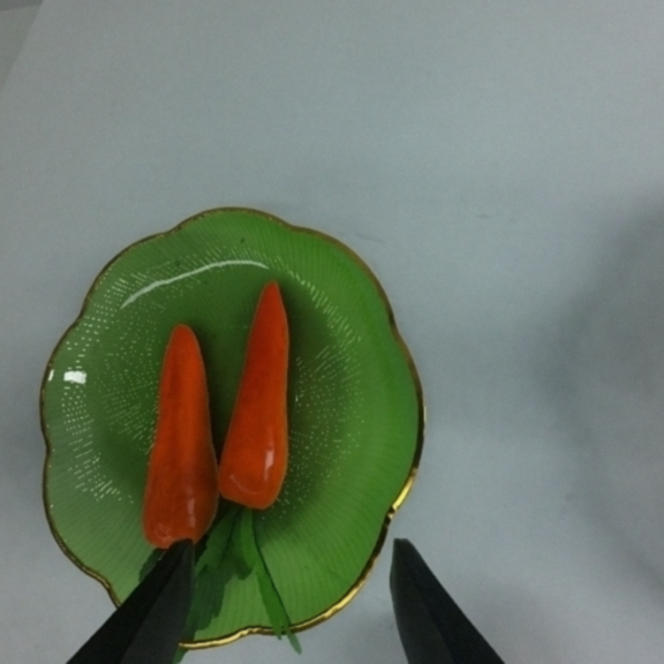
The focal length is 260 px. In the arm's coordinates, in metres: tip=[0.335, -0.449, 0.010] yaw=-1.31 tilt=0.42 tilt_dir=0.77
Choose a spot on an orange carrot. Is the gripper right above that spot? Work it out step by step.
Orange carrot: at (249, 443)
Where the gripper would land: (323, 480)
Gap right in the picture ≈ -0.036 m
Gap up in the picture ≈ 0.027 m
Picture right, in the arm's axes = (cos(yaw), sin(yaw)) = (cos(-1.31), sin(-1.31)) = (0.258, -0.966)
Picture up, in the arm's axes = (-sin(yaw), cos(yaw)) = (0.966, 0.258)
Move = gap right * picture right + gap up * picture up = -0.036 * (0.258, -0.966) + 0.027 * (0.966, 0.258) = (0.017, 0.042) m
Goal = tip + move = (0.335, -0.449) + (0.017, 0.042) = (0.352, -0.407) m
Distance to move = sqrt(0.017^2 + 0.042^2) = 0.045 m
Lined up (within 0.02 m)? 0.045 >= 0.02, so no
